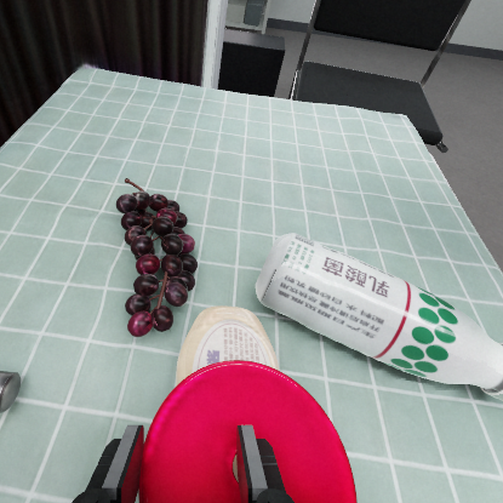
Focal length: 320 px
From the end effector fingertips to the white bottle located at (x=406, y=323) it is 17.6 cm.
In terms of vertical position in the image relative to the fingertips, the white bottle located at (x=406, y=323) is further up.
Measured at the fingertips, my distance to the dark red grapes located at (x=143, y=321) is 12.8 cm.
